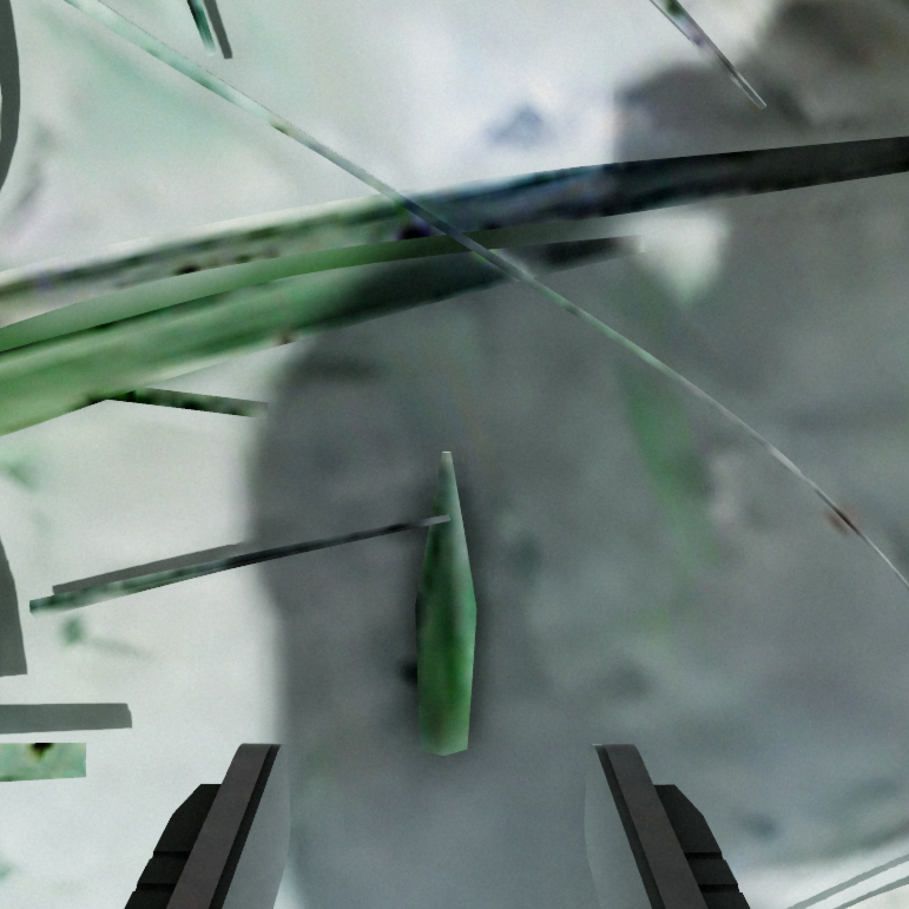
Along the approach vector, what's the offset from the TCP to the surface at 94,600?
Only counting the approach direction, the surface at 94,600 is forward of the fingertip plane by 4.5 cm.
How should I move, left or right, to get my gripper in line with the surface at 94,600?
To bring the tool in line with the surface at 94,600, nudge it left.
Compute the up-down displacement of the surface at 94,600 from the gripper's pointing axis in the gripper's frame.
The TCP, moving up or down in the tool frame to center on the surface at 94,600, needs to go 0.8 cm up.
Determine the axial distance between the fingertips and the flat green strip at 454,669.
Depth-wise, along the approach, the flat green strip at 454,669 lies in front of the fingers by 4.5 cm.
